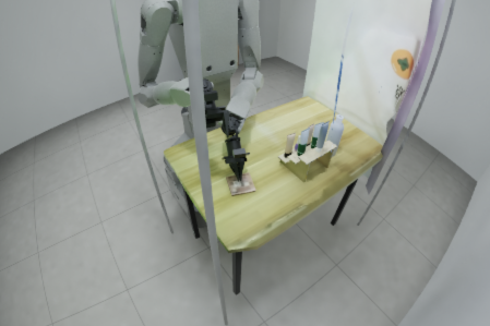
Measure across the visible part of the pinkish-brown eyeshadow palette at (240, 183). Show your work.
Actual size ≈ 9.7 cm
Edges: (229, 186), (253, 181)
Apparent size = √((253 − 229)² + (186 − 181)²) = 25 px
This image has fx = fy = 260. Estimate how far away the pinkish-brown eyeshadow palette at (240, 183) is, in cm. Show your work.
Distance from the camera = focal length × actual size / apparent size = 260 × 9.7 / 25 = 100.9 cm
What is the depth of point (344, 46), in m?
0.574
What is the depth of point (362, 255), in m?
1.559
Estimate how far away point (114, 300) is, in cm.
132.0
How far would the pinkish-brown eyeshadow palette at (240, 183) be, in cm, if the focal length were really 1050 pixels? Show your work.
Distance from the camera = focal length × actual size / apparent size = 1050 × 9.7 / 25 = 407.4 cm
